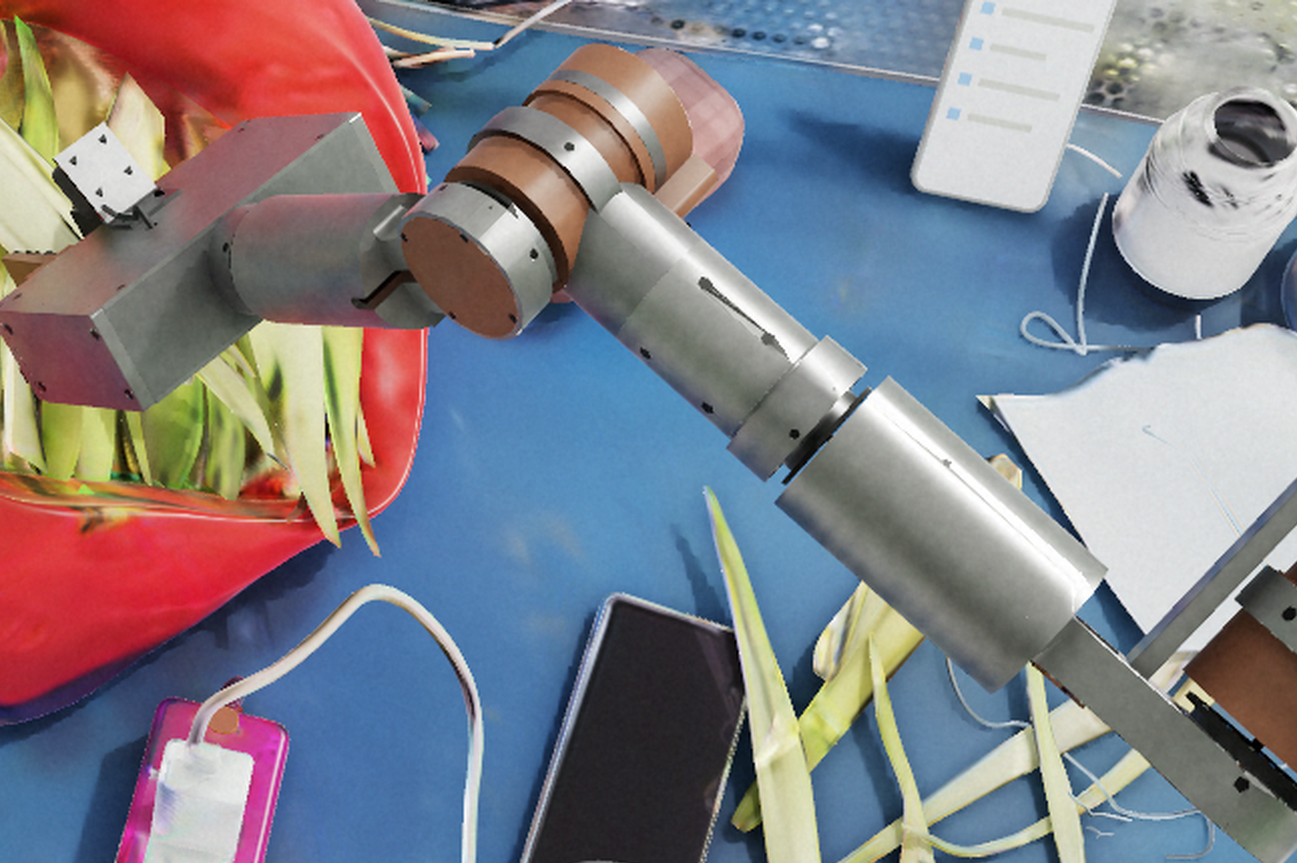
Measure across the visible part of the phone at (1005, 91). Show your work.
Real span ≈ 7.1 cm
Endpoints: (941, 70), (1075, 115)
Span in the image = √((1075 − 941)² + (115 − 70)²) = 141 px
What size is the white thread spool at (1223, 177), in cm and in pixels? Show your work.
Real span ≈ 10.8 cm
Endpoints: (1147, 280), (1282, 98)
Span in the image = √((1282 − 1147)² + (280 − 98)²) = 227 px
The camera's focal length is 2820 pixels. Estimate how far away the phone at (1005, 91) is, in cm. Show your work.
Distance from the camera = focal length × real span ÷ span in the image = 2820 × 7.1 ÷ 141 = 142.0 cm
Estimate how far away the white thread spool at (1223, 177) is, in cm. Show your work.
Distance from the camera = focal length × real span ÷ span in the image = 2820 × 10.8 ÷ 227 = 134.2 cm
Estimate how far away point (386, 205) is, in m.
0.983
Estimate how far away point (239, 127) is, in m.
1.156
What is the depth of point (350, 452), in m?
1.267
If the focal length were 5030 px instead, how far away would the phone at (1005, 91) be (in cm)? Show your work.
Distance from the camera = focal length × real span ÷ span in the image = 5030 × 7.1 ÷ 141 = 253.3 cm
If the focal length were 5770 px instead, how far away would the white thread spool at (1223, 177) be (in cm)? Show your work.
Distance from the camera = focal length × real span ÷ span in the image = 5770 × 10.8 ÷ 227 = 274.5 cm
